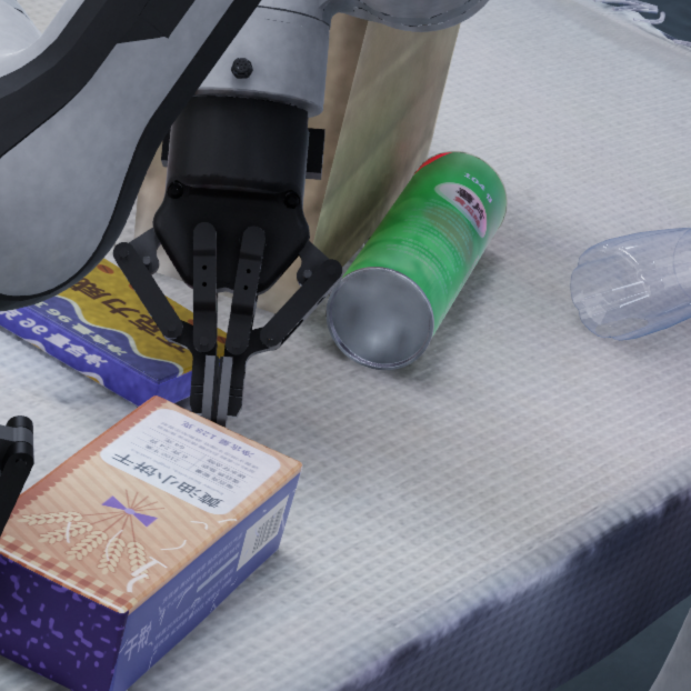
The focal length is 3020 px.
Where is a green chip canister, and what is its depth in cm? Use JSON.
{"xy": [406, 252], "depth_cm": 180.2}
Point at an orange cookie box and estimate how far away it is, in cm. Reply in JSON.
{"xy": [78, 619], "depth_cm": 141.3}
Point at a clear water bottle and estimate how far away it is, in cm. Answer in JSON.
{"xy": [623, 288], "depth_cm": 189.7}
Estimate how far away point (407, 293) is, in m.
1.780
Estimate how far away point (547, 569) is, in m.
1.644
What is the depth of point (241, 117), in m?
1.599
